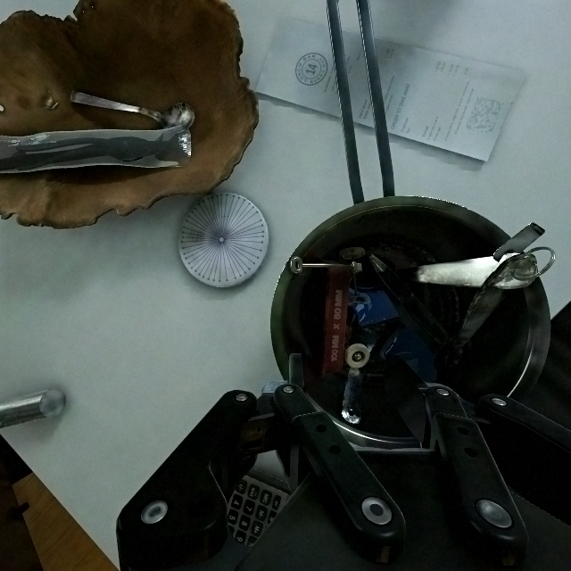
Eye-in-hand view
Looking at this frame, how far are the fingertips from the white paper receipt seen at [480, 109], in cm? Answer: 28.4cm
Which horizontal and vertical shift centers the end effector on the white round disc, in cm? Answer: left: 10.8cm / up: 6.4cm
Determine how far the end effector tips are from the plastic packaging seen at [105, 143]. Answer in cm. Answer: 31.5cm
Is the metal cylinder less than 20cm from where the fingers end? Answer: no
Could you work out how far sideways the hand needs to shift to line up with pixel [522, 126], in cm? Answer: right: 18.8cm
left or right of the gripper, pixel [227, 293]? Answer: left
For this image, determine the depth of the white round disc. Answer in cm. Answer: 30.8cm
